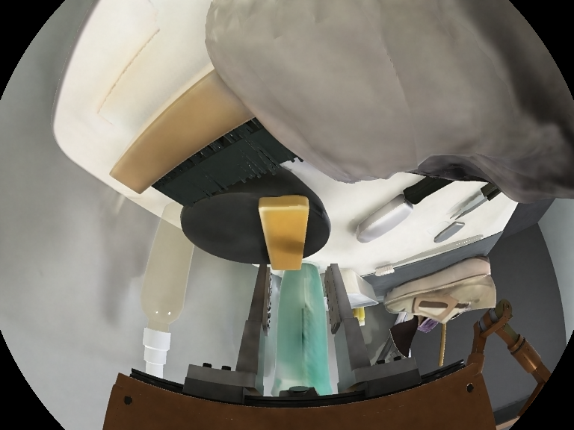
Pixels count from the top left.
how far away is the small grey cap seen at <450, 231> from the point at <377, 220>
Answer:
They're about 0.125 meters apart.
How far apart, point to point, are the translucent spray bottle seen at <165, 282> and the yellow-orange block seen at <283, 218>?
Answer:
Approximately 0.100 meters.
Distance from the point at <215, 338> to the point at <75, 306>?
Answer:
I get 0.150 meters.
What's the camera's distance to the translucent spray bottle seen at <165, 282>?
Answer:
Around 0.129 meters.
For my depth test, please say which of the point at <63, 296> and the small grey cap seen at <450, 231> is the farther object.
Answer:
The small grey cap seen at <450, 231> is further away.
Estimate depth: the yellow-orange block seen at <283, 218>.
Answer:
Approximately 0.102 meters.
